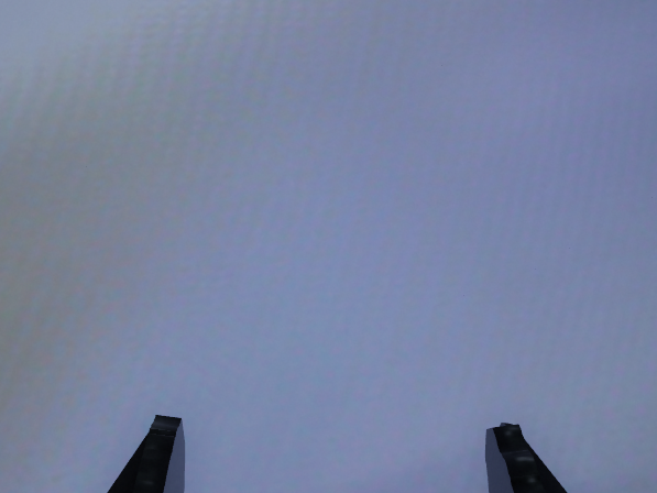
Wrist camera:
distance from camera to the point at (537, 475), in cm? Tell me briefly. Approximately 9.8 cm.
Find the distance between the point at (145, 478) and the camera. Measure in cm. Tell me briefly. 9.7 cm from the camera.
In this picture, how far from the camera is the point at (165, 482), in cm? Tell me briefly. Looks like 9.7 cm.
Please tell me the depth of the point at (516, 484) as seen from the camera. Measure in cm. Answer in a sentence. I'd estimate 9.7 cm.
